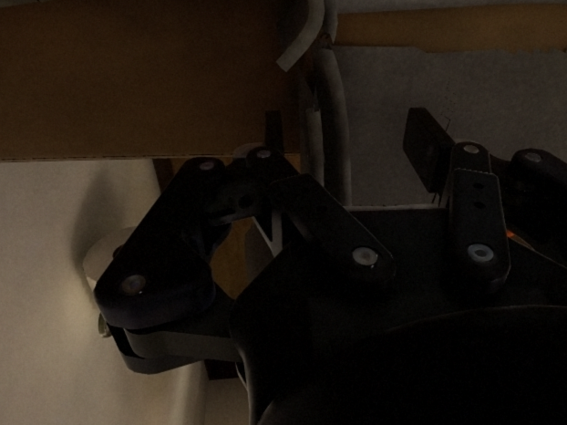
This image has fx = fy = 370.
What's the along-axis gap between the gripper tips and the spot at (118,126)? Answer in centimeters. Around 2.8 cm.
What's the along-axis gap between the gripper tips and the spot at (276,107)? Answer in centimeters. Around 2.7 cm.
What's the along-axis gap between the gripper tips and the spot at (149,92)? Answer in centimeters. Around 2.7 cm.
